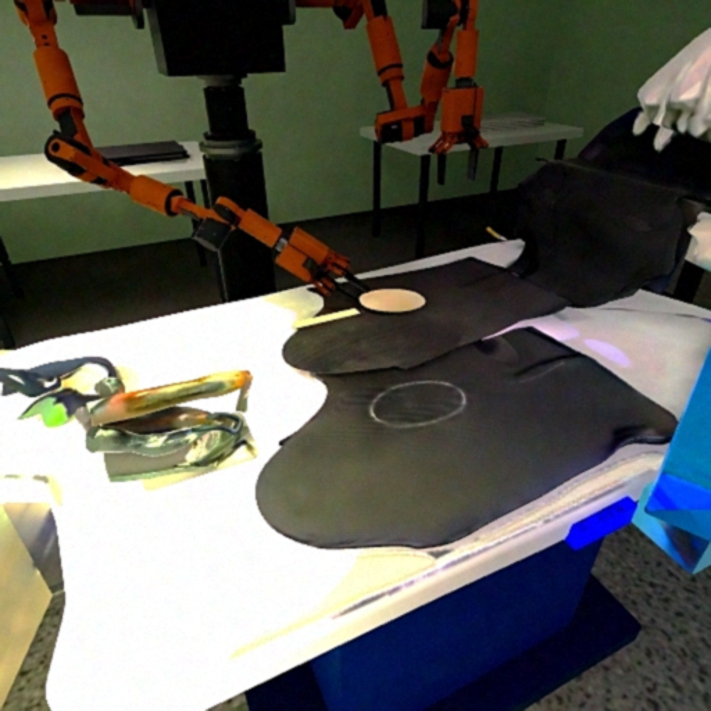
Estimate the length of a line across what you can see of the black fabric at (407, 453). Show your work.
Actual span ≈ 61.1 cm
Edges: (255, 488), (648, 398)
Apparent span = √((648 - 255)² + (488 - 398)²) = 403 px
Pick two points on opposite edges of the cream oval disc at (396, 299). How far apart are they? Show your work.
Actual span ≈ 15.0 cm
Edges: (360, 299), (424, 299)
Apparent span = 424 - 360 = 64 px
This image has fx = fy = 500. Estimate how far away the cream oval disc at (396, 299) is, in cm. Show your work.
Depth = focal length × actual span / apparent span = 500 × 15.0 / 64 = 117.2 cm
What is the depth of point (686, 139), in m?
1.143
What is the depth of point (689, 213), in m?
1.021
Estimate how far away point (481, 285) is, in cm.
119.9
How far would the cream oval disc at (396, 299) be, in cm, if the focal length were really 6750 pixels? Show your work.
Depth = focal length × actual span / apparent span = 6750 × 15.0 / 64 = 1582.0 cm
